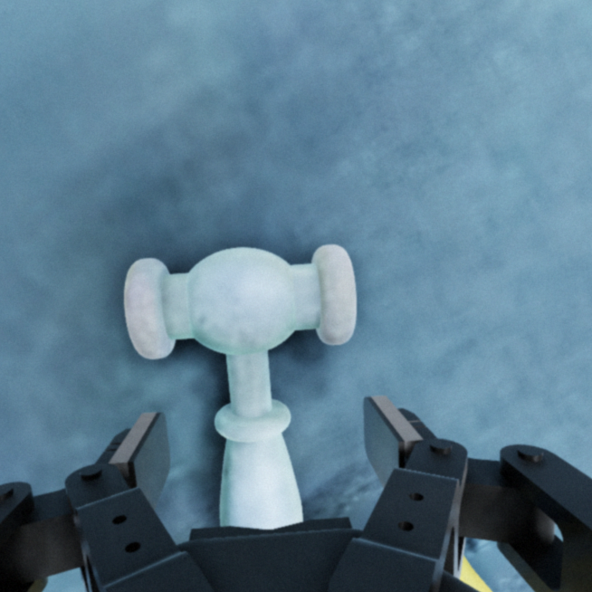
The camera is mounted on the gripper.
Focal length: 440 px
Prompt: Which has the lower depth value, the spot at pixel (215, 223) or the spot at pixel (226, 329)?
Response: the spot at pixel (226, 329)

Prompt: So how far away from us is the toy hammer seen at (222, 315) in this picture?
Response: approx. 13.3 cm

Prompt: I'm checking: the spot at pixel (67, 141) further than 7 cm from the camera? Return a boolean.
Response: true

